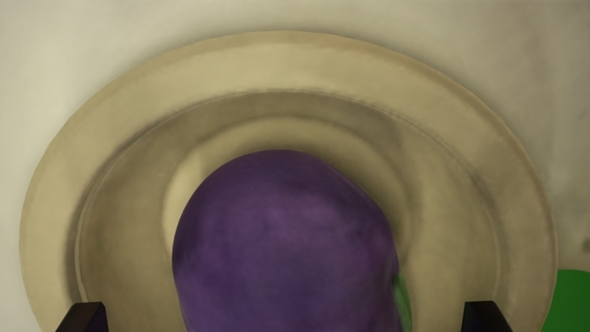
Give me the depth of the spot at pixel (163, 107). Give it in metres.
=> 0.136
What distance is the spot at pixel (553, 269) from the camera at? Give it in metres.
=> 0.155
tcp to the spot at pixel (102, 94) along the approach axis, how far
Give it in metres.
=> 0.011
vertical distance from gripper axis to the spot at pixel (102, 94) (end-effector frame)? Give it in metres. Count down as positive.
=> -0.053
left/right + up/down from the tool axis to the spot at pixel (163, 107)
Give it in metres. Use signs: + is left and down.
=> [+0.031, -0.050]
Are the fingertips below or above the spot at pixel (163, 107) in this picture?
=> below
